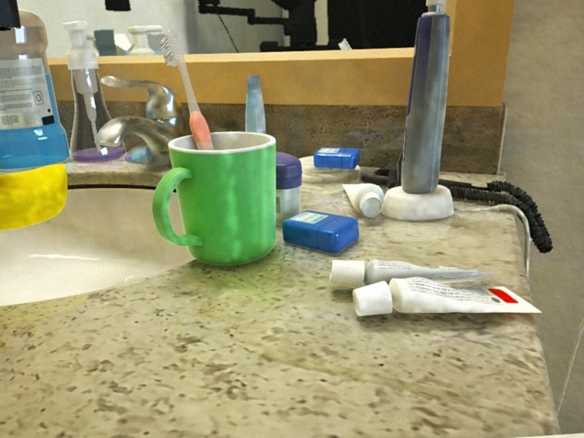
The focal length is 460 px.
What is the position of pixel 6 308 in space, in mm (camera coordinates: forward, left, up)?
(284, 179, -56)

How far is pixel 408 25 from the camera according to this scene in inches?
21.56

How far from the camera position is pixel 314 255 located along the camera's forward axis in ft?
1.145

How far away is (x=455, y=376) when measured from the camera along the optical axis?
21.9 cm

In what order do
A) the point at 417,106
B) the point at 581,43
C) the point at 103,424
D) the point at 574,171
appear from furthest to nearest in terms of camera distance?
the point at 574,171, the point at 581,43, the point at 417,106, the point at 103,424

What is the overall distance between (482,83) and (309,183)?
0.227 metres

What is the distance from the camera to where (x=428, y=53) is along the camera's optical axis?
0.375 m

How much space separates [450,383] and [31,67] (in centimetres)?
64.7

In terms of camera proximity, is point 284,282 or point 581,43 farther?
point 581,43

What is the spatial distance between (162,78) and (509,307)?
1.890ft

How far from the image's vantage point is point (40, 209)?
0.347 m

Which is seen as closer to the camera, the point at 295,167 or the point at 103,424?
the point at 103,424

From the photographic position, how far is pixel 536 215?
0.459 meters

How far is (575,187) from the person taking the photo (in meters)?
0.547

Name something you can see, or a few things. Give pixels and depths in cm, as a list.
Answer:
- yellow duck (0,197): 33.1 cm
- electric toothbrush (415,178): 41.0 cm
- blue floss container (319,228): 35.2 cm
- green mug (243,224): 32.1 cm

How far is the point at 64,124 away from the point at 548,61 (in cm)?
71.4

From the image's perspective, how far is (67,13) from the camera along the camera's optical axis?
71.1cm

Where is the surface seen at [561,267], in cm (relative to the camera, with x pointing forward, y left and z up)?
(58.3, -33.6, -6.1)
